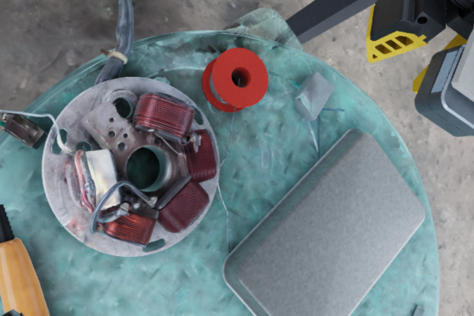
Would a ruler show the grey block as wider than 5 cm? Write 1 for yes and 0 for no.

0

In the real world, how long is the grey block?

3.7 cm

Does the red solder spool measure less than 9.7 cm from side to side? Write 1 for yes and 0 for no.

1

